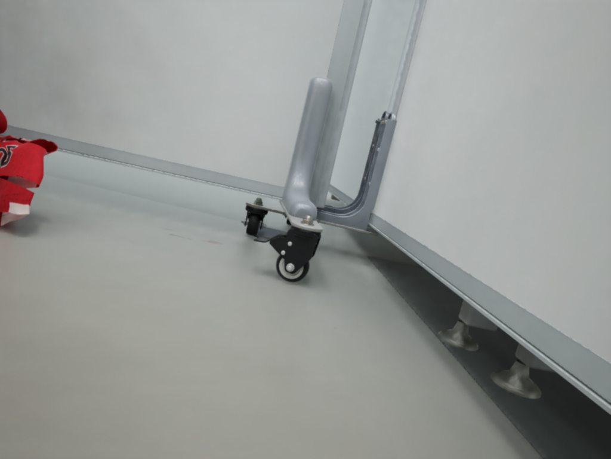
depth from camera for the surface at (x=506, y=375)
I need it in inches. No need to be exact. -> 15 in
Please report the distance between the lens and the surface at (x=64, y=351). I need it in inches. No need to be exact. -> 11 in
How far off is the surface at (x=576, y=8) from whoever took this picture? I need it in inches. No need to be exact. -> 12 in
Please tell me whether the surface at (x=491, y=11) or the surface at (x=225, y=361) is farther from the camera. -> The surface at (x=491, y=11)
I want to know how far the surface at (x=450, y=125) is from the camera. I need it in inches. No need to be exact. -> 20 in
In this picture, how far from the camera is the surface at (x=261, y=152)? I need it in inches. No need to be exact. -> 28 in
